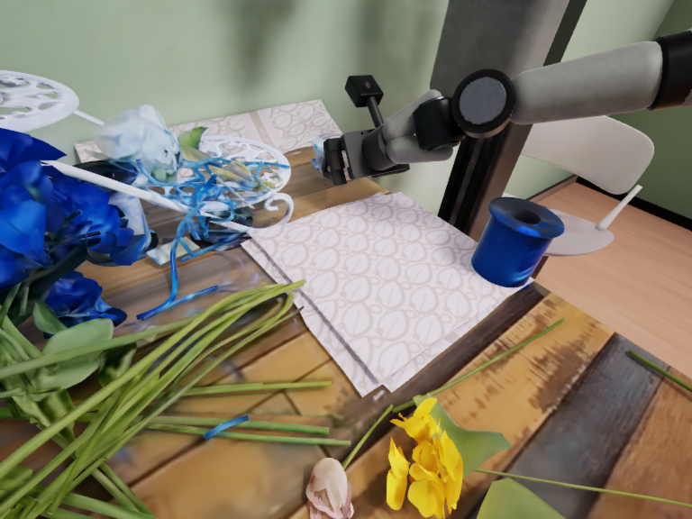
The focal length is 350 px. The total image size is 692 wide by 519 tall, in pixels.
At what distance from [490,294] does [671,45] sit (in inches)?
11.15

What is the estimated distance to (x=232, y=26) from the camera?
0.591 metres

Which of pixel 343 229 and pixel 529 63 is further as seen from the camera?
pixel 529 63

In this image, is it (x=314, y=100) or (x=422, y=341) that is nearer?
(x=422, y=341)

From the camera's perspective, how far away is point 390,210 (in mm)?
563

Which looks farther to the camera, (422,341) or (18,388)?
(422,341)

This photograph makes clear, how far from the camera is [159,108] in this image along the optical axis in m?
0.588

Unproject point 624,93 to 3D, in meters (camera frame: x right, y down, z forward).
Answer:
(0.260, -0.155, 0.326)

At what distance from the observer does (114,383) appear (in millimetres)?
221

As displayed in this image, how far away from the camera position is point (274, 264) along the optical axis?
0.446 meters

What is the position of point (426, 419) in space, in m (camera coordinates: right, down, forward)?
(0.060, 0.118, 0.259)

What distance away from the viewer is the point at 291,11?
0.638 m

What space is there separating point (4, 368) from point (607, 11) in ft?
6.681

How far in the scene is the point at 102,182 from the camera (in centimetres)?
33.3

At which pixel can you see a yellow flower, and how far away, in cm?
(432, 483), 24.0 cm

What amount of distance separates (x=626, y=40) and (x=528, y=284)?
1.987 m

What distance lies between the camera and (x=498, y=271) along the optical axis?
437mm

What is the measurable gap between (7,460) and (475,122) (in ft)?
1.458

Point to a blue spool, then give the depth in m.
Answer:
(524,247), 0.406 m
